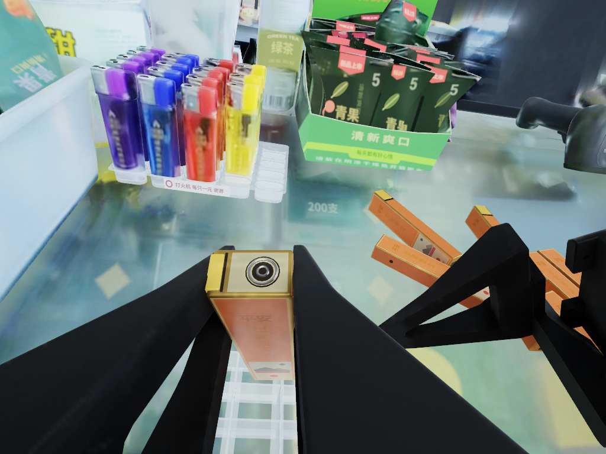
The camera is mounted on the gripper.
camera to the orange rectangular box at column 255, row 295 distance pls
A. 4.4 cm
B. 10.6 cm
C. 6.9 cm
C
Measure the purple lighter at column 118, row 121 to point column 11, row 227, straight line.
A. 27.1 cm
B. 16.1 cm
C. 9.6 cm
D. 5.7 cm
C
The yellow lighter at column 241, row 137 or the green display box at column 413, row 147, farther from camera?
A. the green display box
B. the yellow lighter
A
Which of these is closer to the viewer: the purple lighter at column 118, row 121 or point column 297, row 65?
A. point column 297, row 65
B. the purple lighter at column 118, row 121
B
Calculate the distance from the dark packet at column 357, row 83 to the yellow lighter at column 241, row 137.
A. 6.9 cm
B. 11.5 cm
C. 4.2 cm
B
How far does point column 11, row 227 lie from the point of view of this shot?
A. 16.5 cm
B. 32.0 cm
A
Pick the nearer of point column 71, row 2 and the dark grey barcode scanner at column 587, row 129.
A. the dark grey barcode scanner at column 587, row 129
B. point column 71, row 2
B
